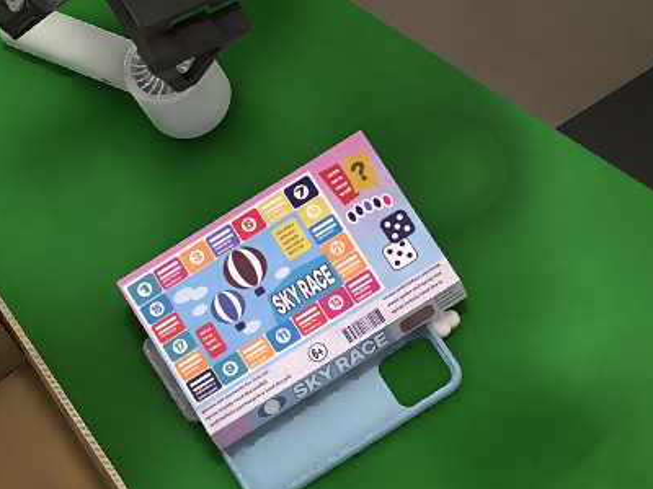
To grasp the colourful board game box @ column 242, row 339, the gripper must open about 0.12 m.
The object referred to as the colourful board game box @ column 242, row 339 is roughly 0.18 m long.
